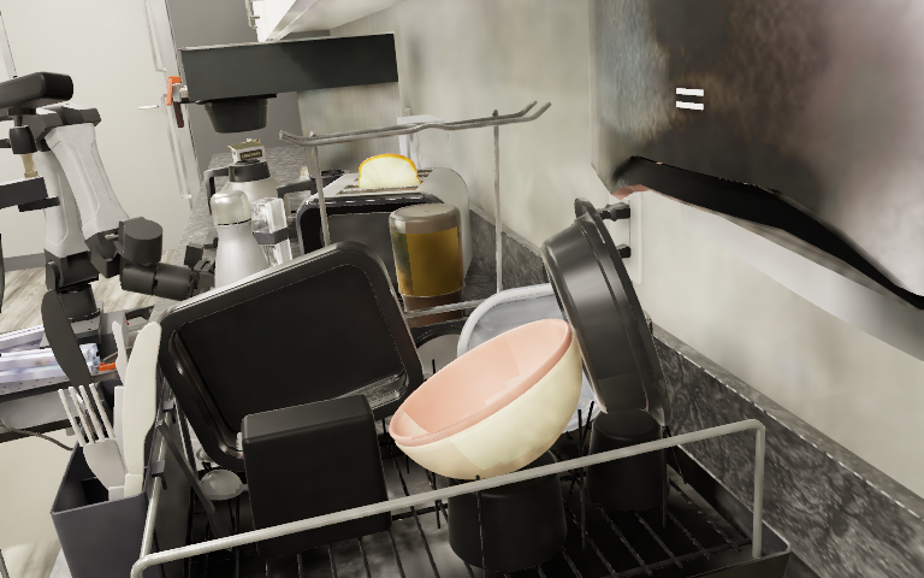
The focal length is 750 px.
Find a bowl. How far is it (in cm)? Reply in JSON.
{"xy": [460, 402], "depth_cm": 58.6}
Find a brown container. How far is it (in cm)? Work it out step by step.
Pixel: (438, 271)
Opposite edges: (395, 271), (464, 264)
Apparent size = √((464 − 395)² + (271 − 264)²) = 69 px
Real size ≈ 8.8 cm
Depth = focal length × real size / apparent size = 750 × 8.8 / 69 = 95.7 cm
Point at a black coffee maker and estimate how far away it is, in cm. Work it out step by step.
Pixel: (326, 86)
Opposite edges: (166, 98), (397, 79)
Apparent size = √((397 − 166)² + (98 − 79)²) = 232 px
Real size ≈ 53.7 cm
Depth = focal length × real size / apparent size = 750 × 53.7 / 232 = 173.6 cm
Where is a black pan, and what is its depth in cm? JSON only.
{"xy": [617, 322], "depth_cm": 48.9}
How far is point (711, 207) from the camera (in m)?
0.28
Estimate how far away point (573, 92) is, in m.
0.91
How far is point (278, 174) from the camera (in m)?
2.73
